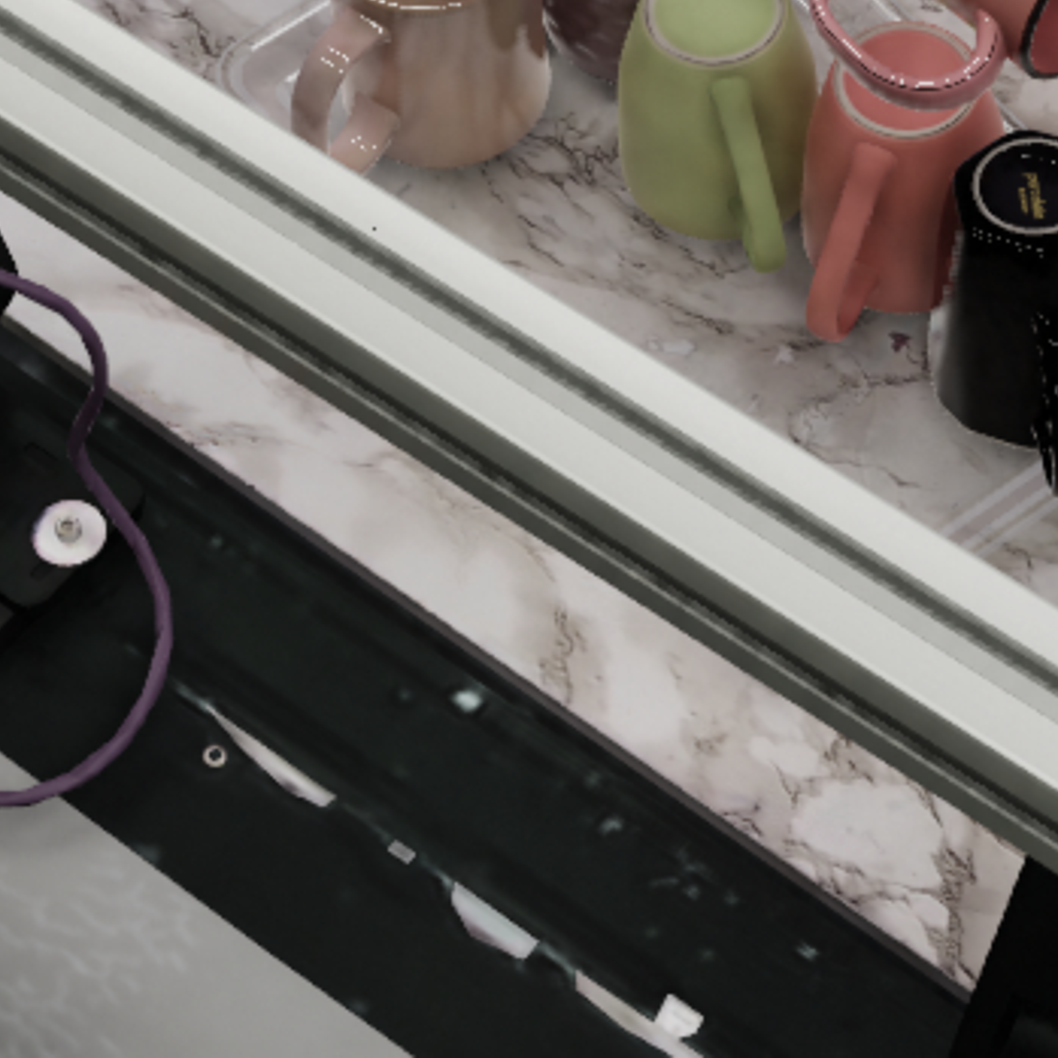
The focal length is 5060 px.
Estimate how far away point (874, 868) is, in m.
1.868
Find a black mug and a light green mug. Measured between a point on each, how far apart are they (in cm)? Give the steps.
Black mug: at (1044, 253), depth ≈ 189.0 cm
Light green mug: at (686, 119), depth ≈ 198.9 cm
Difference across the image ≈ 13.4 cm
Depth difference = 198.9 − 189.0 = 9.9 cm
Straight-line distance = √(difference across the image² + depth difference²) = √(13.4² + 9.9²) = 16.7 cm
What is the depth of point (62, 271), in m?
2.066
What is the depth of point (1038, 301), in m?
1.902
